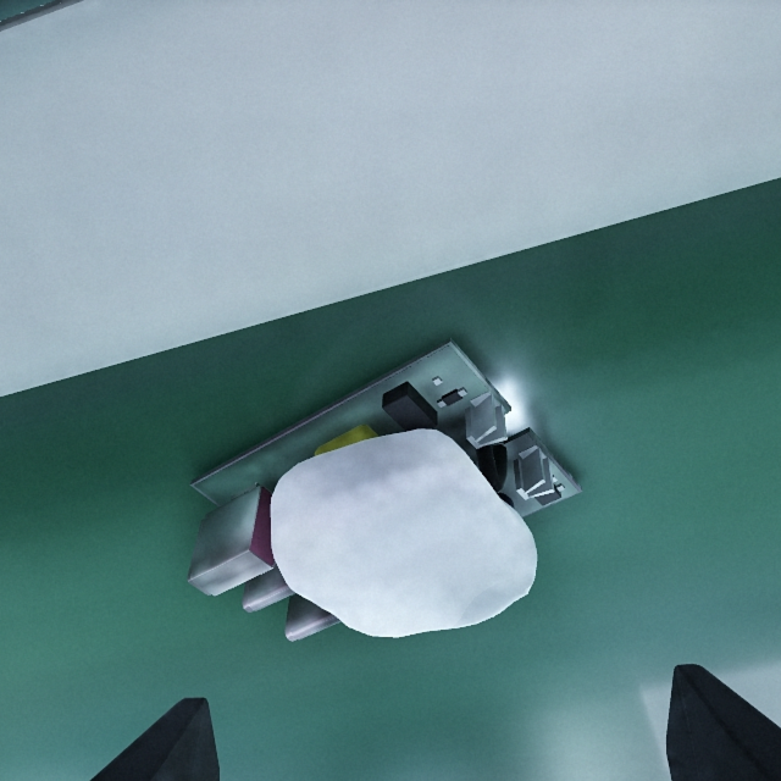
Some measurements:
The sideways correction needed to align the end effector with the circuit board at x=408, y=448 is 0.4 centimeters left.
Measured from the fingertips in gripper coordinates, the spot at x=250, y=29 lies 1.9 centimeters left, 7.9 centimeters up and 1.3 centimeters forward.
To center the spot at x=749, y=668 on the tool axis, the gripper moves 6.4 centimeters right and 4.4 centimeters down.
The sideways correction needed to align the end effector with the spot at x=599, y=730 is 3.6 centimeters right.
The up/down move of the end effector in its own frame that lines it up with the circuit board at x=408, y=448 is 2.7 centimeters up.
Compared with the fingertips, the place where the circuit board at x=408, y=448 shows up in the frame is higher.
